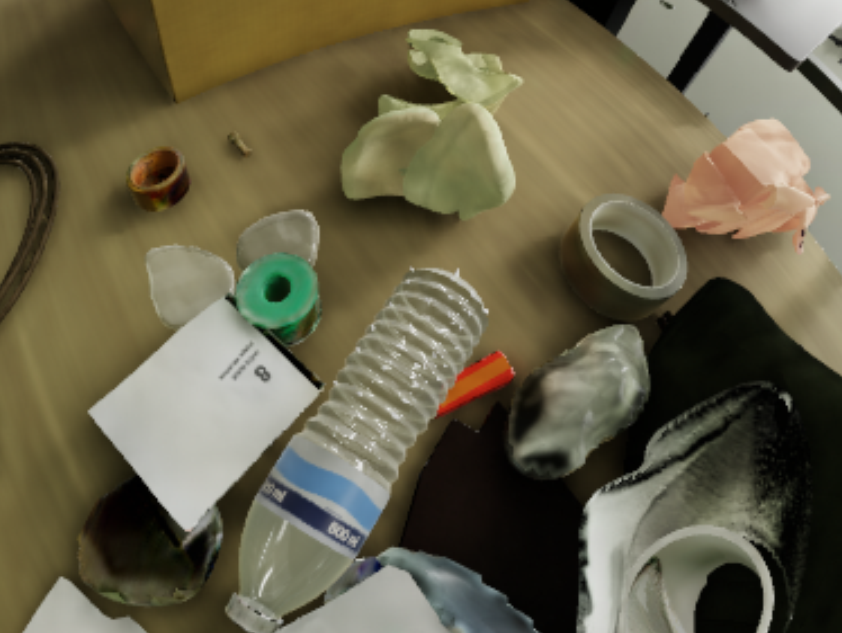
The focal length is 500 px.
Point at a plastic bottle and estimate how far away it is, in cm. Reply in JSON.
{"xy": [314, 471], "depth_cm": 22.8}
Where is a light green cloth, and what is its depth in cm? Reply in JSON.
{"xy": [422, 158], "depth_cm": 32.4}
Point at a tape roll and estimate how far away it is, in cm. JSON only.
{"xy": [626, 219], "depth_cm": 38.3}
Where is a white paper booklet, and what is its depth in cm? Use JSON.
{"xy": [230, 368], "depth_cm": 26.6}
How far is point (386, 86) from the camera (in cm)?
40.5
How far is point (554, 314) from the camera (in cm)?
36.0
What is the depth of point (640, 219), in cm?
37.7
